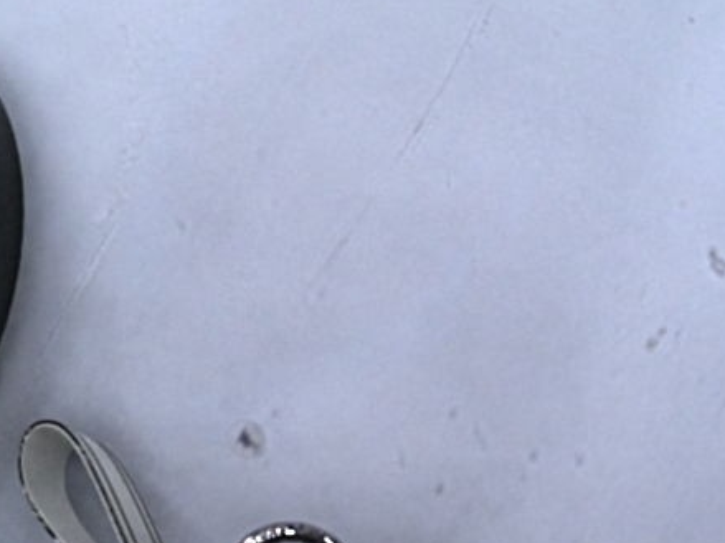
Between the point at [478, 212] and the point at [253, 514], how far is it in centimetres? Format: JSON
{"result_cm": 9.7}
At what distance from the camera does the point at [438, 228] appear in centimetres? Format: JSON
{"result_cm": 14.7}
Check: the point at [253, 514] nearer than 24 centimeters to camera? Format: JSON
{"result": true}
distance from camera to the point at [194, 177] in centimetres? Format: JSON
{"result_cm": 14.4}
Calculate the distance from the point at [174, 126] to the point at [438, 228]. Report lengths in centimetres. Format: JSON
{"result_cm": 7.6}
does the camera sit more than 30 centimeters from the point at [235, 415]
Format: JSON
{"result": false}
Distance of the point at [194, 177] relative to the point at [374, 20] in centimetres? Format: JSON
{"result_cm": 6.8}
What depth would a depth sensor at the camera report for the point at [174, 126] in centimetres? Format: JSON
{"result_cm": 14.6}
